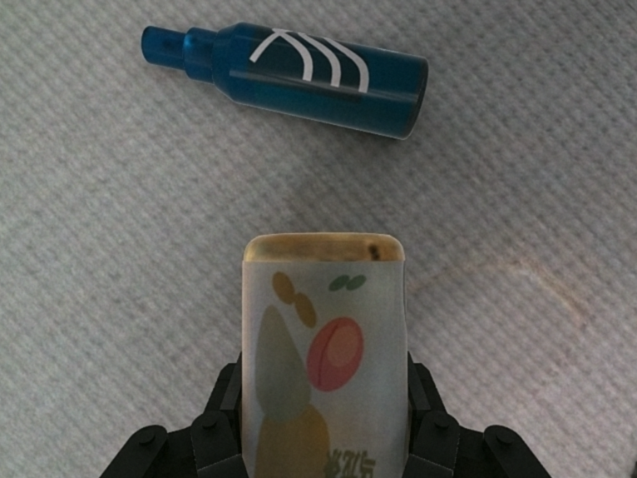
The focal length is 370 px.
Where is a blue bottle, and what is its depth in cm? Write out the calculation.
Pixel: (264, 52)
Edge pixels: (141, 44), (423, 100)
Size in the image = √((423 − 141)² + (100 − 44)²) = 288 px
True size ≈ 14.7 cm
Depth = focal length × true size ÷ size in the image = 370 × 14.7 ÷ 288 = 18.9 cm
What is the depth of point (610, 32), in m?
0.220
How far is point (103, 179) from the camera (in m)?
0.218
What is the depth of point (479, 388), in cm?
21.6
